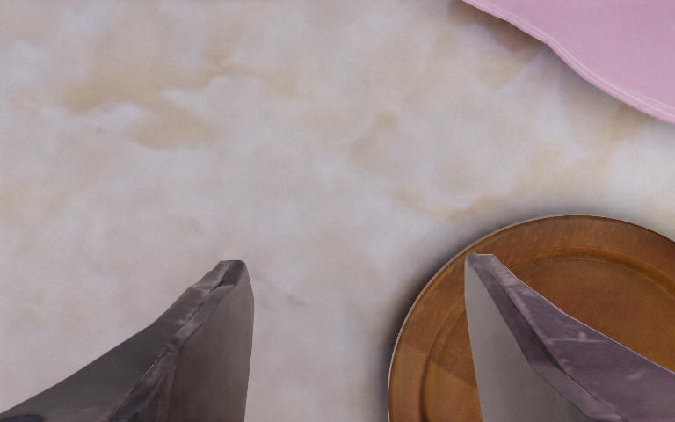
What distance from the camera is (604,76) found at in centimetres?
20.2

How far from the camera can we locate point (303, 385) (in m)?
0.24

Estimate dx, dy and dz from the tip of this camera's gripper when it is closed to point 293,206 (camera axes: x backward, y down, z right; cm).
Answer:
(-9.1, -1.0, -1.7)

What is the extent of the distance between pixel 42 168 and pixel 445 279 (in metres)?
0.13

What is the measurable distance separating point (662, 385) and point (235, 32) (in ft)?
0.60

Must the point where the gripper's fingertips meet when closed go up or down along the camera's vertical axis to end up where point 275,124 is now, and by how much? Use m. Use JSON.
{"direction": "up", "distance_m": 0.035}

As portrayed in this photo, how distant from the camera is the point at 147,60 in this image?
234mm

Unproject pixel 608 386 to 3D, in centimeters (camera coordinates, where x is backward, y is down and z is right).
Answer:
(-8.0, 1.9, 2.9)

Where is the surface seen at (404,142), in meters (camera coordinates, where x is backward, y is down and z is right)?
(-0.232, -0.021, 0.021)

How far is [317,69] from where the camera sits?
23.2cm

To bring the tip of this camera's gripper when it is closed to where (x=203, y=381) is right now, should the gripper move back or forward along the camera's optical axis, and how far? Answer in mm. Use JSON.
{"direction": "back", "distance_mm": 34}

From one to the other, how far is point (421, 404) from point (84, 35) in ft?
0.51

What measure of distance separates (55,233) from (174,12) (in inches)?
3.13

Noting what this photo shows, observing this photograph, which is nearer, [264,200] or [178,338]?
[178,338]

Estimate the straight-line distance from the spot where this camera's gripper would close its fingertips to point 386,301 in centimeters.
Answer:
9.4

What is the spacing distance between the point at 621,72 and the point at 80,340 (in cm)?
18.2

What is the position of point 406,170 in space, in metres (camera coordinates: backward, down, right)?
(-0.232, -0.012, 0.022)

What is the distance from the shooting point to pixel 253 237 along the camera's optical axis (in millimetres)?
235

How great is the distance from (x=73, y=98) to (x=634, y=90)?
0.549ft

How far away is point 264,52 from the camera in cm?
23.2

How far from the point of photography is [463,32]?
9.03 inches

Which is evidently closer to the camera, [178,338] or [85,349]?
[178,338]

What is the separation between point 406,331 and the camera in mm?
222

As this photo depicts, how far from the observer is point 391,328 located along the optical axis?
234mm

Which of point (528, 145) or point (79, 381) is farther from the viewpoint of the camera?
point (528, 145)
